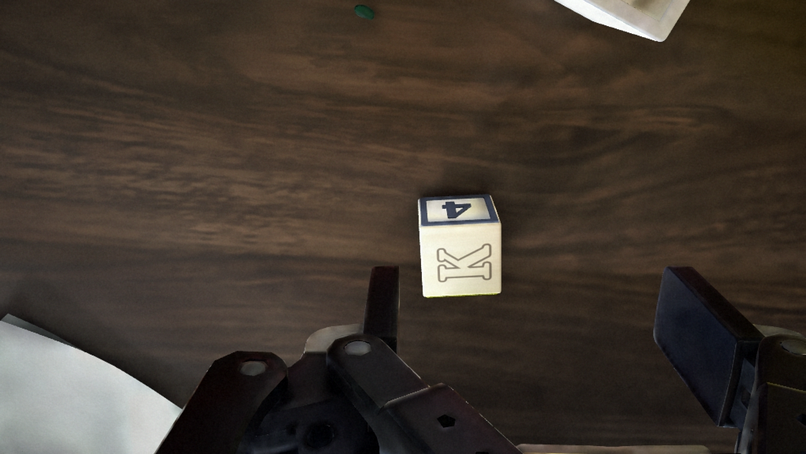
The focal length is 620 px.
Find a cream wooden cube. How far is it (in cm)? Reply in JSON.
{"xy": [452, 243], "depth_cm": 22.2}
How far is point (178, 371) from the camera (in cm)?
27.9
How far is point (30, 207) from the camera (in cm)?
24.8
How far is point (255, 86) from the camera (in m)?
0.230
